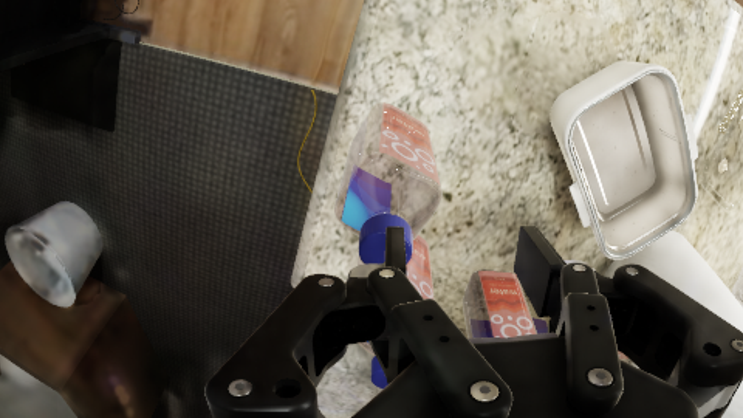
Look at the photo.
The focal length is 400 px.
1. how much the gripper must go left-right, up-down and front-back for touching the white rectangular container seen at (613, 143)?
7.8 inches right, 0.3 inches up, 8.1 inches forward.
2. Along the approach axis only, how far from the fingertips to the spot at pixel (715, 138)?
8.2 inches.
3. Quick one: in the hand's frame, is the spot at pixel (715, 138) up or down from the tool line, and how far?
0.6 inches up.
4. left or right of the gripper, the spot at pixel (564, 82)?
Right.
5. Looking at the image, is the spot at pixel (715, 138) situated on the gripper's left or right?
Right.
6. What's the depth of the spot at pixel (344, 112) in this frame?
14.5 inches.
